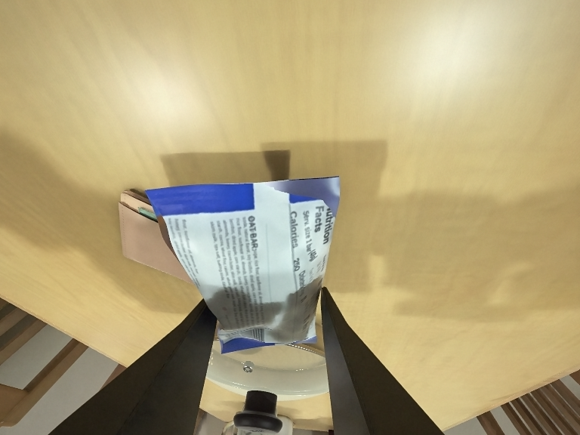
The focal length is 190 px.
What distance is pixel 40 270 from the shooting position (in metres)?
0.207

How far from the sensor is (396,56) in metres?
0.081

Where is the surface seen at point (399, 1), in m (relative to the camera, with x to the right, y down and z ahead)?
(0.041, -0.081, 0.072)

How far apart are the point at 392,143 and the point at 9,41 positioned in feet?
0.618

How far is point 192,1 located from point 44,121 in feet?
0.365

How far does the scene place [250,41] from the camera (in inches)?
3.24

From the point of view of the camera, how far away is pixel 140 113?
4.07 inches

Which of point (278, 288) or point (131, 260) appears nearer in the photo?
point (278, 288)

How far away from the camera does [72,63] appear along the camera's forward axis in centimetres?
9.2

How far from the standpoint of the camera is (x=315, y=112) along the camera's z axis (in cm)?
9.6

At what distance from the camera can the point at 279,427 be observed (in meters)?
0.205

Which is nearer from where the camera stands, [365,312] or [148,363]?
[148,363]

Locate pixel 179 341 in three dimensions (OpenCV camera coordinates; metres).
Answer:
(-0.045, 0.050, 0.078)

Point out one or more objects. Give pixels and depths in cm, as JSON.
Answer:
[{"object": "chair", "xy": [558, 420], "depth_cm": 45.1}, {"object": "blue white packet", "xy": [267, 286], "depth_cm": 8.1}]

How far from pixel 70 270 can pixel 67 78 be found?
20.2 centimetres

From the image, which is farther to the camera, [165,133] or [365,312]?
[365,312]

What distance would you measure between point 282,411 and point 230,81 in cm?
77.8

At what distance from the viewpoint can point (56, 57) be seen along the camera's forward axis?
91 mm
